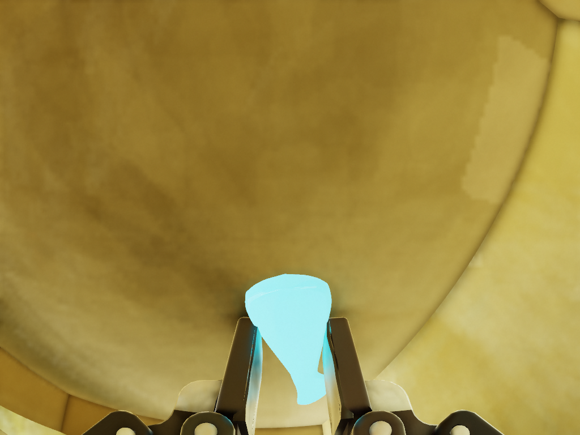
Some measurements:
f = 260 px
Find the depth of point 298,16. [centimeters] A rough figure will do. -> 3 centimetres
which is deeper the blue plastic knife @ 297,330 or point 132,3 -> the blue plastic knife @ 297,330
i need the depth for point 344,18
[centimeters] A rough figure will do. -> 3 centimetres
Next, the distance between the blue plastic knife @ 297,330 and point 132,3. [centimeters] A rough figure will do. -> 9 centimetres
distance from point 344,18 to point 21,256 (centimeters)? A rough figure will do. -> 13 centimetres
